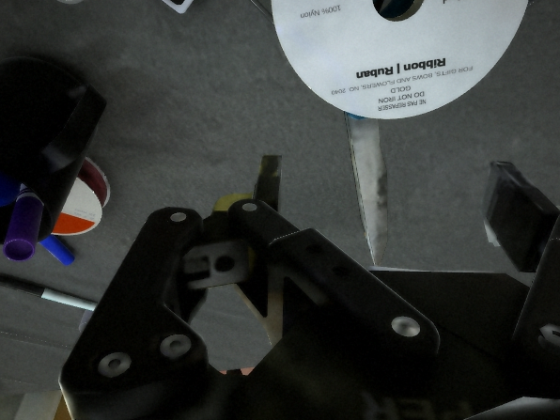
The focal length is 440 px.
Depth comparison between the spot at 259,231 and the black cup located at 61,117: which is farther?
the black cup located at 61,117

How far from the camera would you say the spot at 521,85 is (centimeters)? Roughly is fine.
30 cm

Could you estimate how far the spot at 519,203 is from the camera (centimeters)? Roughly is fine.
14 cm

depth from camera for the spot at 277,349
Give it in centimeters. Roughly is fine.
8 cm

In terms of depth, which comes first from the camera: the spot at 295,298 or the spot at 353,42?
the spot at 295,298

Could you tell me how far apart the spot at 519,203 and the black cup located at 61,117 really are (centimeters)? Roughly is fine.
26 cm

